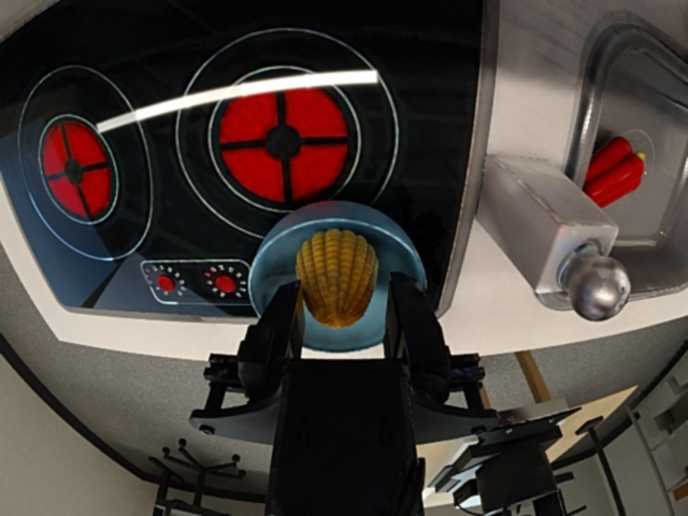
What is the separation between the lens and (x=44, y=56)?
3.46 inches

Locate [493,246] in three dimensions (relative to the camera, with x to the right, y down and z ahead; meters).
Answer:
(0.084, -0.006, 0.166)

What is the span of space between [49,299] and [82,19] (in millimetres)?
220

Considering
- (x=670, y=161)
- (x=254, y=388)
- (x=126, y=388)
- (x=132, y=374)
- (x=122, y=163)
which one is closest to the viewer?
(x=254, y=388)

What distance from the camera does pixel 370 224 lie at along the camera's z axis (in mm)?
117

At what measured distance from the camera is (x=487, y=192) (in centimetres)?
13.8

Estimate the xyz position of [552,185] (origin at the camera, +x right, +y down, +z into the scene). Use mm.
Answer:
(86, -30, 111)

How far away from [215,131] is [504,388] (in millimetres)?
1594

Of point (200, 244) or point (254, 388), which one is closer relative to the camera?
point (254, 388)

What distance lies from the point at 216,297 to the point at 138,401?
1.782m

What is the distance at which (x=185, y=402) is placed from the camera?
1.342 meters

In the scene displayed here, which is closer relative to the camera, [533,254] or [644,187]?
[533,254]

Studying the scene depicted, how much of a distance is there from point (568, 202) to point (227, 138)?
14.2 centimetres

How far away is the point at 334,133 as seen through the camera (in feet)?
0.417

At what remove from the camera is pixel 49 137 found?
11.4 cm

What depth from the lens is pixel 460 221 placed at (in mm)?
152

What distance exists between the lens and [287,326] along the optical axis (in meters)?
0.112
